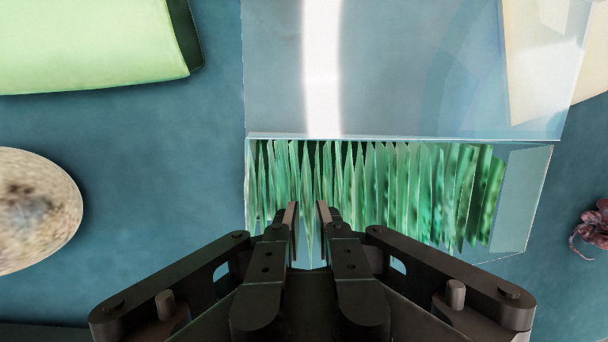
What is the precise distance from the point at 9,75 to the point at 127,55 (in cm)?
7.9

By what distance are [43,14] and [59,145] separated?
0.097 meters

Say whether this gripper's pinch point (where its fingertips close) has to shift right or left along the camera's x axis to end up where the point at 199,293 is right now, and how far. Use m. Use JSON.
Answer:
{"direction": "left", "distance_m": 0.041}

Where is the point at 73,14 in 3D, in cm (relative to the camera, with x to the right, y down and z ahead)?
(-16.4, -11.1, 16.3)

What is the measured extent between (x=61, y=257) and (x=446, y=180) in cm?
35.1

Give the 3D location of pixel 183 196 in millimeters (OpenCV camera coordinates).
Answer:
(-117, 25, 223)

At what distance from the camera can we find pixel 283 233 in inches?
4.26

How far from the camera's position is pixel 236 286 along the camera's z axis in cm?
10.2

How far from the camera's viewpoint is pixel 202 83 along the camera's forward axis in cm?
20.5

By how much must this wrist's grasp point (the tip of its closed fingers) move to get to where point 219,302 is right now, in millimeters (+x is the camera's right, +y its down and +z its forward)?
(-28, 9, -82)

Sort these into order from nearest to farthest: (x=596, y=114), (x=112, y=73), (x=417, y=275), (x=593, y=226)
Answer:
(x=417, y=275) < (x=112, y=73) < (x=596, y=114) < (x=593, y=226)

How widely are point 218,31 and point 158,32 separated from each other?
0.152 ft

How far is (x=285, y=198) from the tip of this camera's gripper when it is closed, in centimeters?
2.2

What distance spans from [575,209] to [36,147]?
63.7cm

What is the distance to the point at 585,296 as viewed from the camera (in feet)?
1.258

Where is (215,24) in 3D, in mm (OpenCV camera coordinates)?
(-76, -125, 197)

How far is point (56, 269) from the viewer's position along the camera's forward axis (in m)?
0.215

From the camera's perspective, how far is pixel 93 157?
0.659 feet

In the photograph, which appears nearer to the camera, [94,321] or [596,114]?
[94,321]

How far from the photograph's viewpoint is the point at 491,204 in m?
0.203

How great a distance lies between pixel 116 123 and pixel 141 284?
180 mm

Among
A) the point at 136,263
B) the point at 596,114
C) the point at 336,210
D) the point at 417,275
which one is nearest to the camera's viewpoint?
the point at 417,275

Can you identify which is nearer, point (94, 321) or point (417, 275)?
point (94, 321)

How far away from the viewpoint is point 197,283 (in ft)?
0.277

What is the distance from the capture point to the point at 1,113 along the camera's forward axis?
0.182 meters

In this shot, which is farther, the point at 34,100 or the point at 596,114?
the point at 596,114

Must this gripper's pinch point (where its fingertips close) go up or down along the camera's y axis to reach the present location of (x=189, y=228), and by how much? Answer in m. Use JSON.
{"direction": "down", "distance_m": 0.026}
